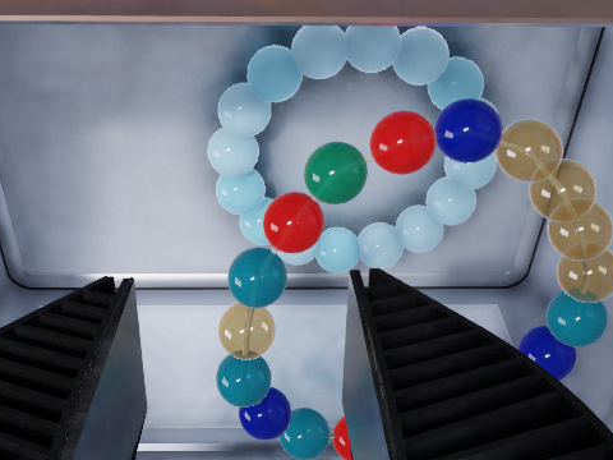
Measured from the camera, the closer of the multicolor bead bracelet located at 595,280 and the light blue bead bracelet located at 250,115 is the multicolor bead bracelet.
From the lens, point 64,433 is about 7.2 cm away.
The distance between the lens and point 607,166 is 15.6 cm.
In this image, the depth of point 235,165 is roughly 16.1 cm.
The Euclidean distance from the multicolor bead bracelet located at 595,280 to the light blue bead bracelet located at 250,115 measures 8.0 cm.
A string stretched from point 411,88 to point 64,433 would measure 11.8 cm.
